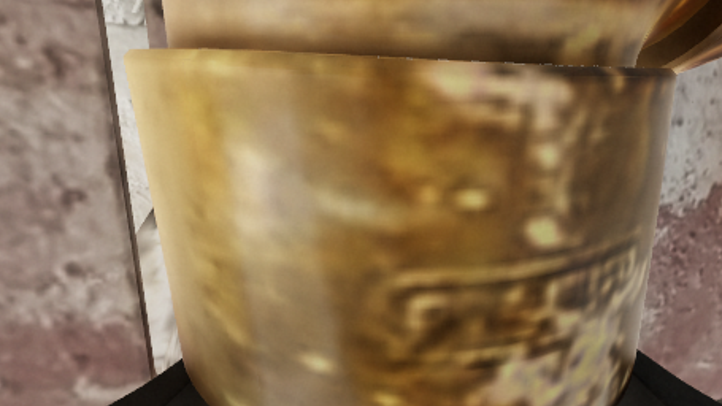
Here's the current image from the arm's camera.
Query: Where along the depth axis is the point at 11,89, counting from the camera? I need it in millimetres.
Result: Somewhere near 123 mm.
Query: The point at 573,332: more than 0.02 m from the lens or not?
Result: yes
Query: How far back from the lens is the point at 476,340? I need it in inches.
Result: Approximately 2.0 in.
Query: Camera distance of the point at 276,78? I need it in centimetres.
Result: The point at 276,78 sits about 4.5 cm away.
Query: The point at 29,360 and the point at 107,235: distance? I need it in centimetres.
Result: approx 4.4 cm
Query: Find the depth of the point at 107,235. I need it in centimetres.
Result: Around 14.0 cm.
